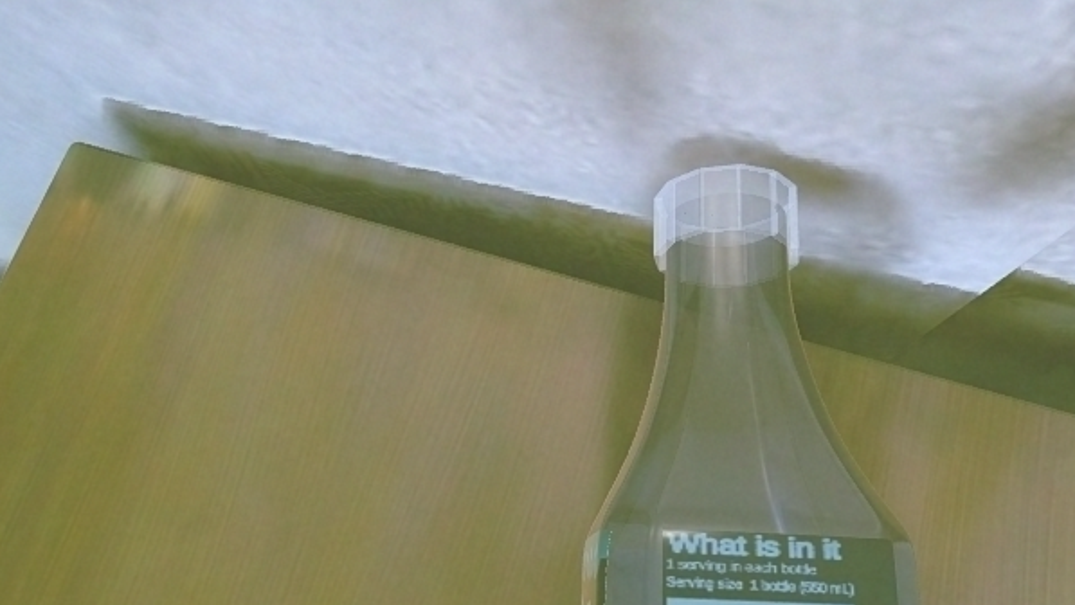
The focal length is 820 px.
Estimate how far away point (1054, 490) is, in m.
0.223
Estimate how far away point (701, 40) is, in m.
0.170
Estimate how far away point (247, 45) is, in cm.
21.0
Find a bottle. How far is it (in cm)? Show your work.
Location: (746, 512)
Opposite edges: (591, 529), (903, 529)
Size in pixels = 903 - 591 = 312 px
Actual size: about 6.1 cm
Depth = focal length * actual size / size in pixels = 820 * 6.1 / 312 = 16.0 cm
